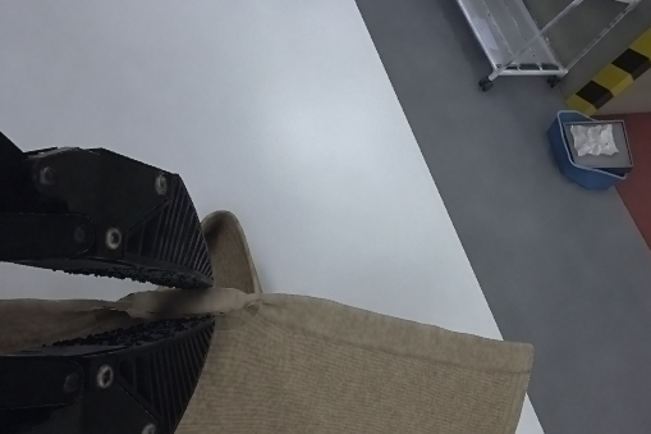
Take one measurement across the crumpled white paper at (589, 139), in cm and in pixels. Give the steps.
Physical size ≈ 13.9 cm
Edges: (574, 140), (612, 139)
Size in pixels = √((612 − 574)² + (140 − 139)²) = 38 px
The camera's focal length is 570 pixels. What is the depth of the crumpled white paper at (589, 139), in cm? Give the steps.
Distance = focal length × physical size / size in pixels = 570 × 13.9 / 38 = 208.5 cm
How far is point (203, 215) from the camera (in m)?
0.451
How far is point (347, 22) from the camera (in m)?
0.643
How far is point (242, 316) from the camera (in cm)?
21.2
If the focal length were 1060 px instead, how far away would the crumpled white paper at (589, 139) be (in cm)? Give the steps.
Distance = focal length × physical size / size in pixels = 1060 × 13.9 / 38 = 387.7 cm
